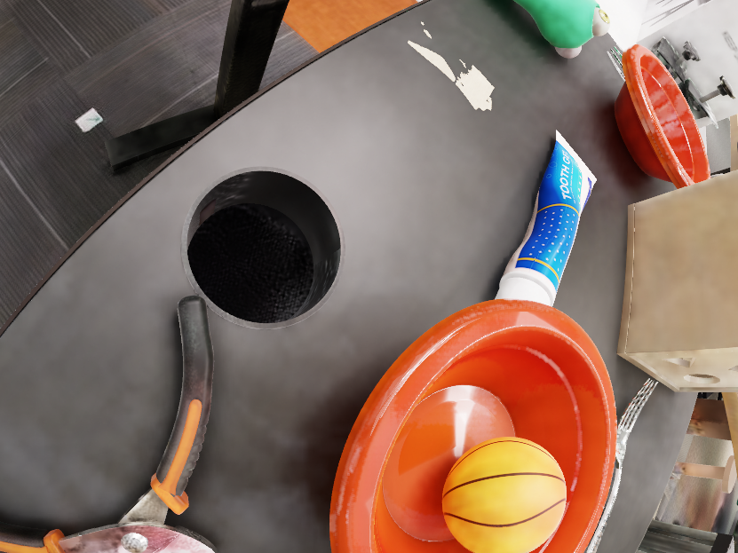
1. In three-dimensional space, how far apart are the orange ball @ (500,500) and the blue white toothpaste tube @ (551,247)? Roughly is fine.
about 14 centimeters
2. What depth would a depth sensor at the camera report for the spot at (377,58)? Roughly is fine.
about 23 centimeters
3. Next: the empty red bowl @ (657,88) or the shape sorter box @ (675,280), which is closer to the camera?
the shape sorter box
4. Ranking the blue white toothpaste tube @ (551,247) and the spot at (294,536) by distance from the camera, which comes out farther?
the blue white toothpaste tube @ (551,247)
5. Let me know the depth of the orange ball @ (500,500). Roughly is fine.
about 15 centimeters
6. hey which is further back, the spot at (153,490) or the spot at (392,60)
the spot at (392,60)
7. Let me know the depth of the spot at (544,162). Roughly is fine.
about 28 centimeters
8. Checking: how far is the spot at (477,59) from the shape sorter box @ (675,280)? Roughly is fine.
about 22 centimeters
